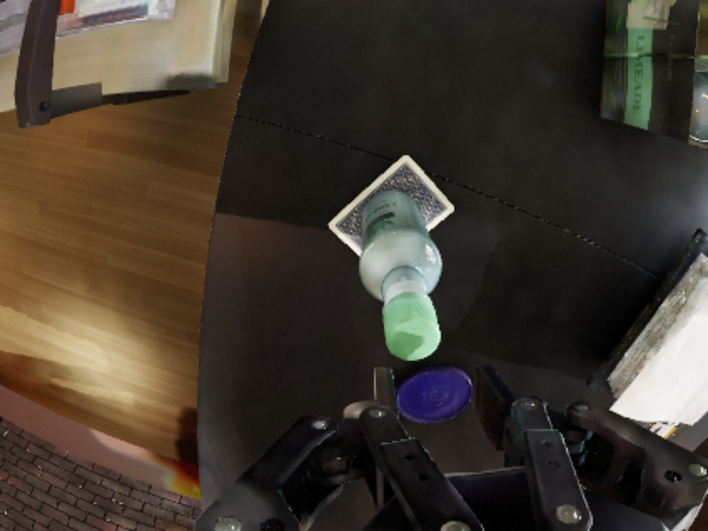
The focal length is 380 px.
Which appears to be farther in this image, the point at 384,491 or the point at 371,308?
the point at 371,308

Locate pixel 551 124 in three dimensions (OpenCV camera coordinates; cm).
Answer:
(16.0, -12.1, 27.5)

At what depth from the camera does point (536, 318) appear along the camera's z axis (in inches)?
14.29

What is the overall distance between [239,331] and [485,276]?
0.25 meters

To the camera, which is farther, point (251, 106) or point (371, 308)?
point (371, 308)

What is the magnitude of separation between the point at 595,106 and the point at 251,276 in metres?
0.34

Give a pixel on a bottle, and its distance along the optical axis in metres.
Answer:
[393,226], 0.229 metres

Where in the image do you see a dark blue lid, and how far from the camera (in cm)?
(451, 391), 40.2 cm

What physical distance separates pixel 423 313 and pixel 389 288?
0.111ft

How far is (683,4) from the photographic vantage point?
136mm

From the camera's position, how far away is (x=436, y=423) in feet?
1.44

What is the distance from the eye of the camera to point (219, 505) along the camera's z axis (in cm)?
7.2

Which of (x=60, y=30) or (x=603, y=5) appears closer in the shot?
(x=60, y=30)

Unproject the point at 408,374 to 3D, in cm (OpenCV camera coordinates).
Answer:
(5.7, 11.7, 39.6)

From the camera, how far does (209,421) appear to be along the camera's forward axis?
44.6cm

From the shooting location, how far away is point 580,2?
22.3 cm

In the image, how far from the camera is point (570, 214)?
12.20 inches

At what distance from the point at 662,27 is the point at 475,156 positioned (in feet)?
0.60

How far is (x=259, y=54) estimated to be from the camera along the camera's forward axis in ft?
0.85
